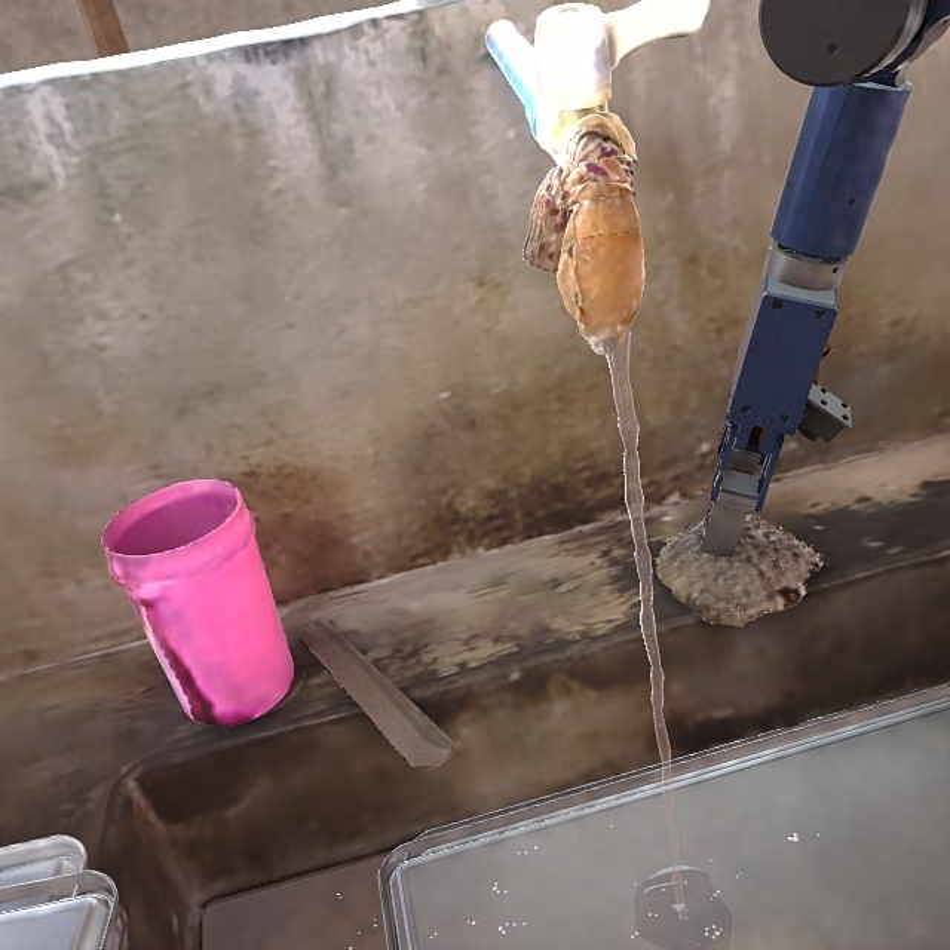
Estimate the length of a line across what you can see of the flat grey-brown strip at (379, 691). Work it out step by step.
Physical size ≈ 2.7 cm
Endpoints: (362, 709), (390, 681)
Size in pixels = √((390 - 362)² + (709 - 681)²) = 40 px
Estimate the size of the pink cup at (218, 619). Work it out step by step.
Physical size ≈ 16.2 cm
Endpoints: (154, 491), (264, 712)
Size in pixels = √((264 - 154)² + (712 - 491)²) = 247 px
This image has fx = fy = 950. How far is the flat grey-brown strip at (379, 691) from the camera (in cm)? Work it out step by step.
Distance = focal length × physical size / size in pixels = 950 × 2.7 / 40 = 64.1 cm
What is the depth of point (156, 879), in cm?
58.6
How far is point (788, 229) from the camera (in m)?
0.514
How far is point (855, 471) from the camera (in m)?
0.752
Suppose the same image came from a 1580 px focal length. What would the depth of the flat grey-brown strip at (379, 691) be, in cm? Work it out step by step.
Distance = focal length × physical size / size in pixels = 1580 × 2.7 / 40 = 106.7 cm
